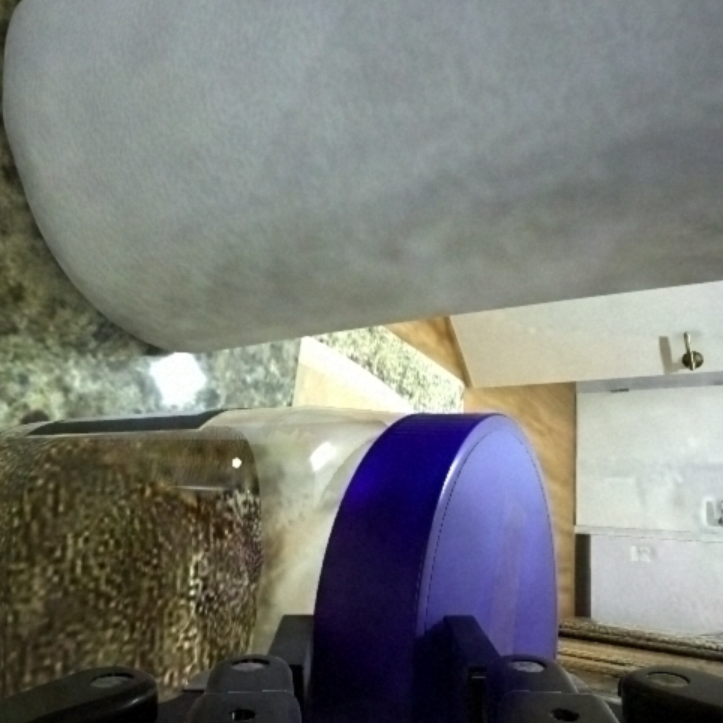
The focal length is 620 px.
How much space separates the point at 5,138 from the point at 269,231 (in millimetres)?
133

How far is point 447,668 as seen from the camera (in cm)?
12.3

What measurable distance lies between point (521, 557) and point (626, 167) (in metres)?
0.110

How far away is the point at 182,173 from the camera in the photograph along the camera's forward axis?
19.9cm

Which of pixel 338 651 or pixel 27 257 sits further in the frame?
pixel 27 257

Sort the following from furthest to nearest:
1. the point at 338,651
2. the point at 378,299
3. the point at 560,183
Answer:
1. the point at 378,299
2. the point at 560,183
3. the point at 338,651

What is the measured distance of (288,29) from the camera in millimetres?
164

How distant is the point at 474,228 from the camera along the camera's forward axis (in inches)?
6.46

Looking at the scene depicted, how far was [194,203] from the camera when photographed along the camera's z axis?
0.202m

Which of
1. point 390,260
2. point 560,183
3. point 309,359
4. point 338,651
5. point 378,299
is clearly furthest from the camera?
point 309,359

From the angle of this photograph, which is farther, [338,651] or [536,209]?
[536,209]

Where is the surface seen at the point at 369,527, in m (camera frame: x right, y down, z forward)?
(0.002, 0.036, 0.134)

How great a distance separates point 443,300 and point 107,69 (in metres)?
0.134

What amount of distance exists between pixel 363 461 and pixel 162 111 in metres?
0.128

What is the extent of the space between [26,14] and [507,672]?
0.287 meters

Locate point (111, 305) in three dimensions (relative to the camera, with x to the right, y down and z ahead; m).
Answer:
(-0.106, -0.024, 0.264)

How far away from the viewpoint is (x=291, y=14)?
6.41 inches

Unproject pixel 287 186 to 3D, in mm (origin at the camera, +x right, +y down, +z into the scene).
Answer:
(-22, -51, 181)

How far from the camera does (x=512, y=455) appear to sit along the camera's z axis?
178 mm

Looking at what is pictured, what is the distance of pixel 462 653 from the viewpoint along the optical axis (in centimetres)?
10.6

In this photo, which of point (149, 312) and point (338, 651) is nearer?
point (338, 651)

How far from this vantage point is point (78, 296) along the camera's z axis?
0.875ft

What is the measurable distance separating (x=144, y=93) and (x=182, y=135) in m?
0.020
